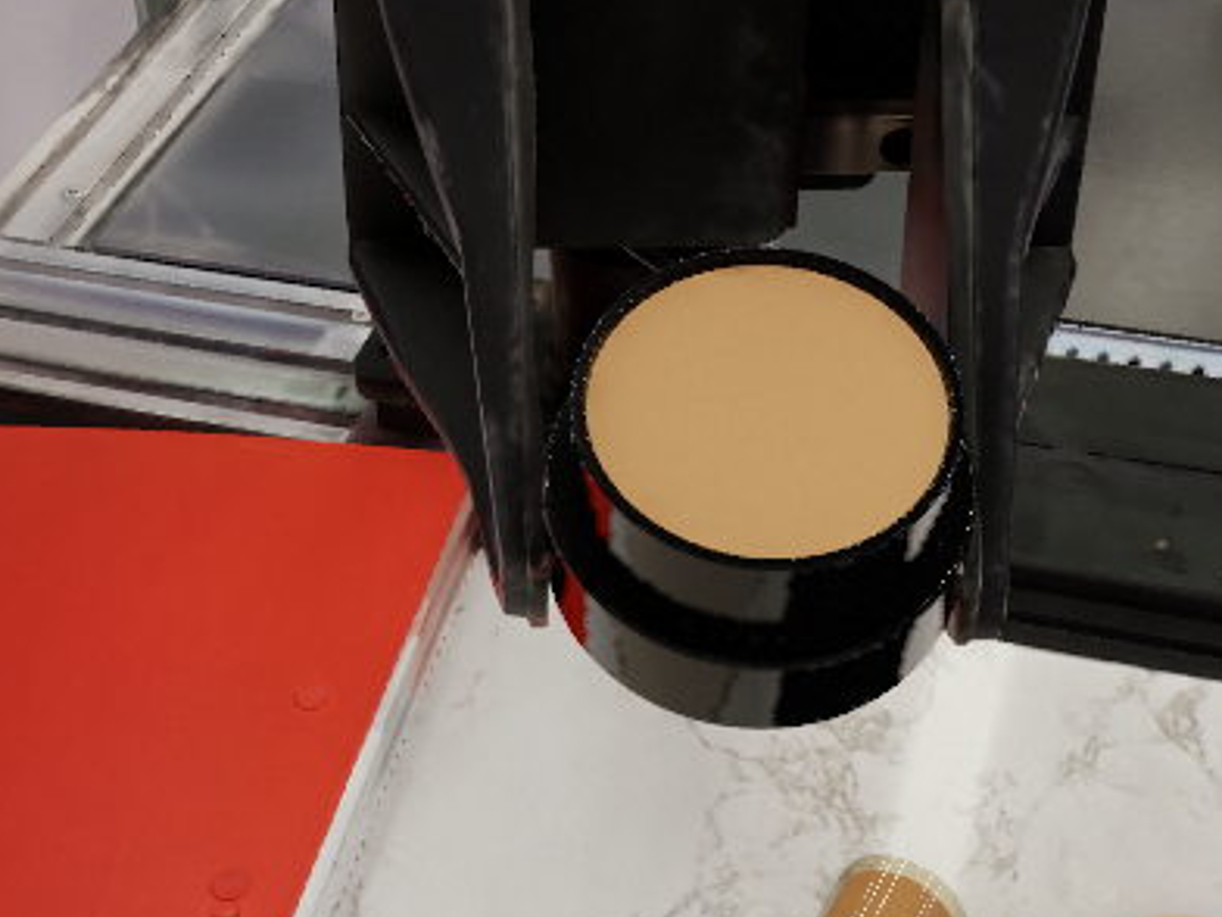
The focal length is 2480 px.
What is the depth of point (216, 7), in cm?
114.4
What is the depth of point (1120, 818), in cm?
72.1
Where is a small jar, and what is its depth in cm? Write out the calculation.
Position in the image: (805, 453)
Endpoints: (760, 247), (760, 729)
Size in the image = 729 − 247 = 482 px
Physical size ≈ 5.1 cm
Depth = focal length × physical size / size in the image = 2480 × 5.1 / 482 = 26.2 cm
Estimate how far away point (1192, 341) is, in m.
0.892
